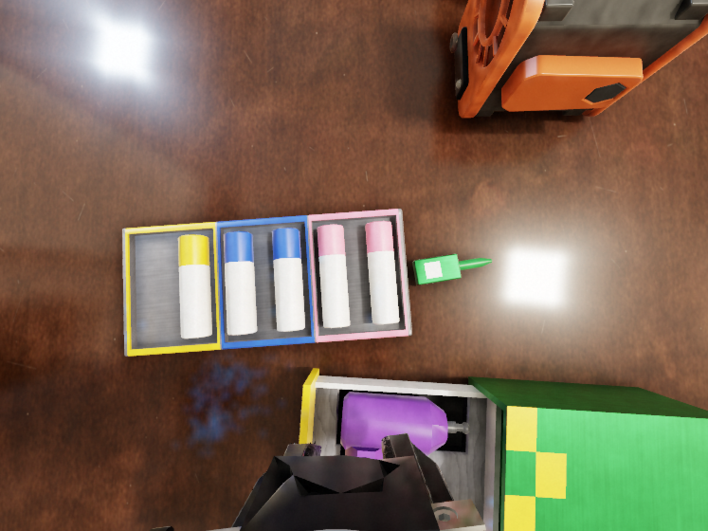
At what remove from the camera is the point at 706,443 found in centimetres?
15.4

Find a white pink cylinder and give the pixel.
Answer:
(336, 295)

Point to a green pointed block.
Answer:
(449, 270)

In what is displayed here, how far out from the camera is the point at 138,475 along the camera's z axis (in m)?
0.210

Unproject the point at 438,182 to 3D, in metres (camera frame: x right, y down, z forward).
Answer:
(0.057, -0.056, 0.223)

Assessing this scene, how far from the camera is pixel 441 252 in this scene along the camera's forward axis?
219mm

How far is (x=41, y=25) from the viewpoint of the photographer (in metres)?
0.236

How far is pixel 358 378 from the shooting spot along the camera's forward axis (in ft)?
0.674

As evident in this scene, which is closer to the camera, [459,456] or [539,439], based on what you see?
[539,439]

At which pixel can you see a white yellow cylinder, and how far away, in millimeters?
(194, 275), 200 millimeters

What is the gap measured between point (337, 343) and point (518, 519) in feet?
0.413

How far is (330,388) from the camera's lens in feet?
0.630

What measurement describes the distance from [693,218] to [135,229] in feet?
1.195

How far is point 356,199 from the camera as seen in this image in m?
0.223

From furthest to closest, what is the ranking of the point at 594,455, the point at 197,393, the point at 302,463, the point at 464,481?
the point at 197,393 → the point at 464,481 → the point at 594,455 → the point at 302,463

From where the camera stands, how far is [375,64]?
0.756ft

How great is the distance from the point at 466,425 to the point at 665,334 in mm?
148

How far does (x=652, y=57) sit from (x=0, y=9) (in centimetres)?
41.1

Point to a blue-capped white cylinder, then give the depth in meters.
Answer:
[245,301], 0.199 meters

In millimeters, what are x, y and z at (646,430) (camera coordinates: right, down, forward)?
(138, 78, 154)

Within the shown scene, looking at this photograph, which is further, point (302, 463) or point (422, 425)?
point (422, 425)
